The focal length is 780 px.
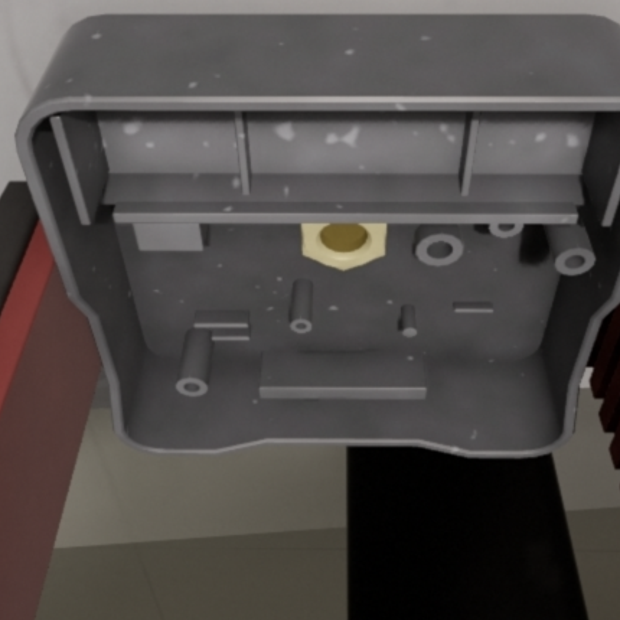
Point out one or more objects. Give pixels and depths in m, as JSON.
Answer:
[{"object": "dark grey plastic housing", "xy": [211, 304], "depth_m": 0.102}]

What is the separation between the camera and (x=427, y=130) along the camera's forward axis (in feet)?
0.24

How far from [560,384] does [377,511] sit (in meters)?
0.52

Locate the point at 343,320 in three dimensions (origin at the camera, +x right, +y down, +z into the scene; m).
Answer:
(0.005, 0.001, 0.104)

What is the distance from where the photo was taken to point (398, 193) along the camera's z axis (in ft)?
0.25

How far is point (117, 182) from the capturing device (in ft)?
0.26

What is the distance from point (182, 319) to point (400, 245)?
3.1 centimetres

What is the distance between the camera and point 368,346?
10.8 centimetres

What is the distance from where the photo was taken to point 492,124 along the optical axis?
73mm

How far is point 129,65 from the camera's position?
6.3cm

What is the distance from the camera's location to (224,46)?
0.06 m

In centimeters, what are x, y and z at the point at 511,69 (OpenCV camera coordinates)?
(1.7, -2.0, 6.1)

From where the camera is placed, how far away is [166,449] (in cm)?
10.3
